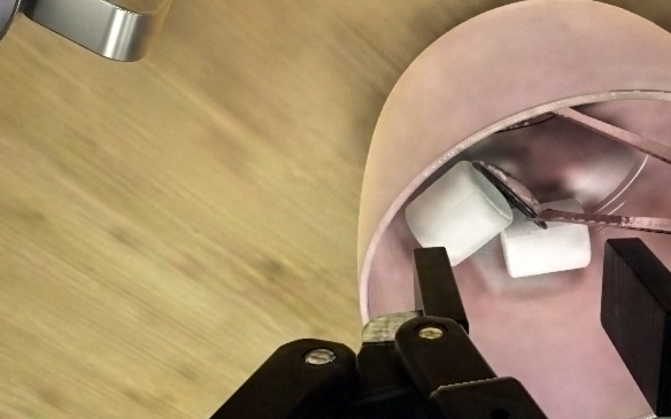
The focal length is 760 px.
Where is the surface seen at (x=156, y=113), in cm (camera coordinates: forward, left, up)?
(28.0, 6.5, 3.5)

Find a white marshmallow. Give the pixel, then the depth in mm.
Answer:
[461, 203], 263 mm

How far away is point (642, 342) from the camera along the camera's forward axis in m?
0.143

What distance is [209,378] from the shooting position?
36.6 centimetres

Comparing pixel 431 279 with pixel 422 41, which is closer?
pixel 431 279

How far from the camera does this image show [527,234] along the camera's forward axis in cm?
27.5

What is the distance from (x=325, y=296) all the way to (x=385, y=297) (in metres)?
0.087

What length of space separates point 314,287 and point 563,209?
0.367ft

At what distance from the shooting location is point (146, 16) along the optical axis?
0.178 m

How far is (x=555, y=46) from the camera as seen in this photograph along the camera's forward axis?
0.196 meters

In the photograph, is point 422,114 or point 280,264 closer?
point 422,114

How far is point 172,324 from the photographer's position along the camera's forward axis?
1.131 ft

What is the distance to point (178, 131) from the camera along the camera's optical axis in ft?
0.935

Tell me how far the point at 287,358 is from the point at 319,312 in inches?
8.69

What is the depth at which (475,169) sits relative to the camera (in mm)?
275

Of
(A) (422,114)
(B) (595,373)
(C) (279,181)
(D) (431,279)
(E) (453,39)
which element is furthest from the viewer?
(C) (279,181)

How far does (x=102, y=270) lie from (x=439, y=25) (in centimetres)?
17.4

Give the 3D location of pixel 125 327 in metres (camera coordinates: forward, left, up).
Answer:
(0.346, 0.095, -0.054)
